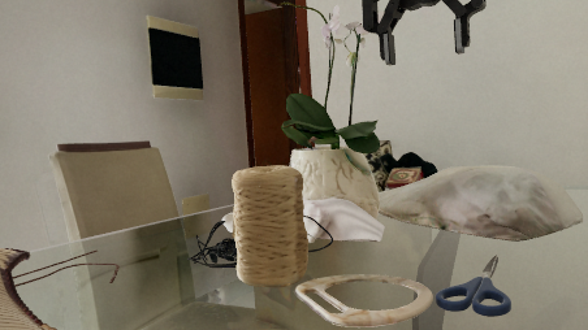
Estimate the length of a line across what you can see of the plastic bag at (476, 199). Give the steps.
True span ≈ 39.5 cm
Edges: (389, 190), (580, 211)
Apparent span = sqrt((580 - 389)^2 + (211 - 190)^2) = 192 px
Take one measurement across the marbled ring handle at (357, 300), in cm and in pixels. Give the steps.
True span ≈ 13.7 cm
Edges: (301, 300), (433, 300)
Apparent span = 433 - 301 = 132 px
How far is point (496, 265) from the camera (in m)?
0.592
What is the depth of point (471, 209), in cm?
78.7
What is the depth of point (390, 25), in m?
0.595
